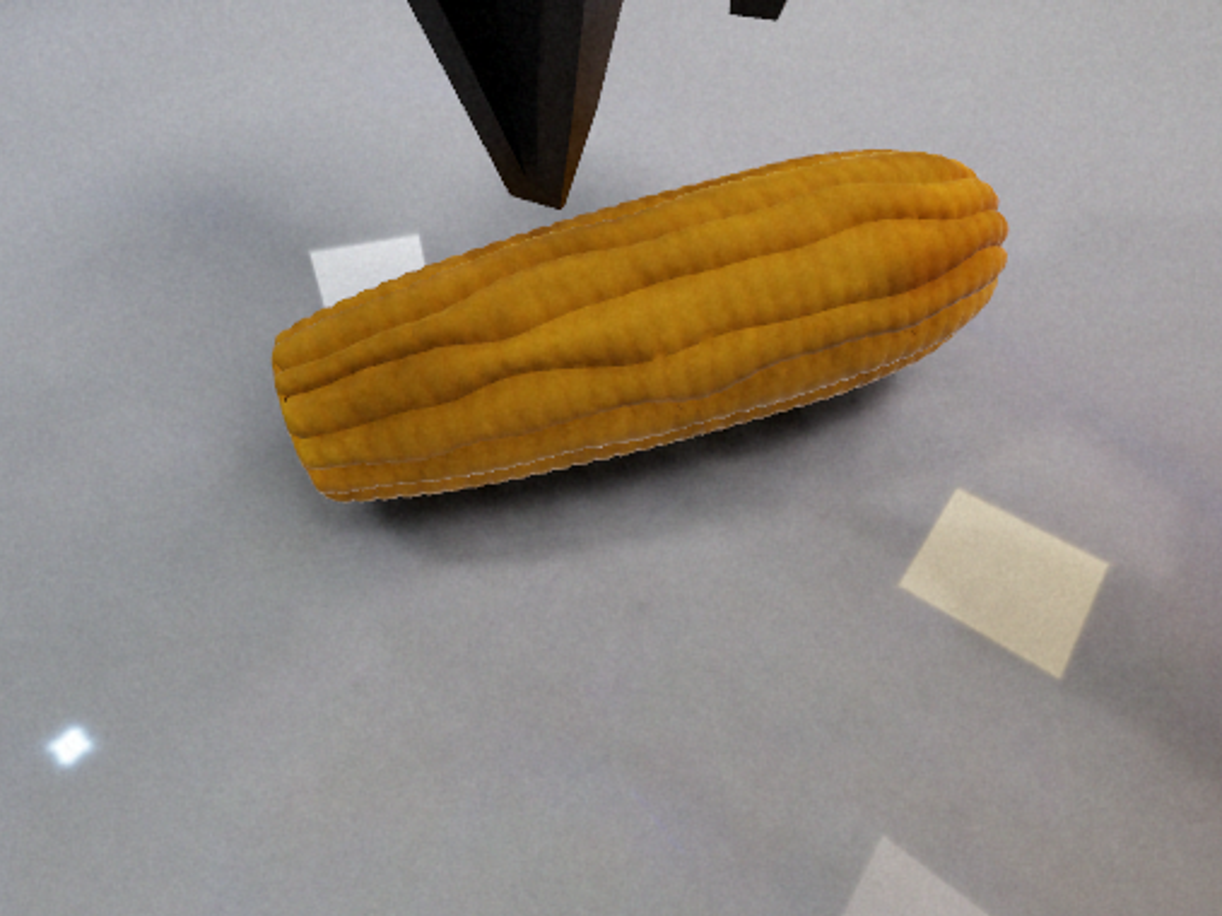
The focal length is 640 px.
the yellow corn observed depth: 0.123 meters.
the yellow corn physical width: 0.050 meters.
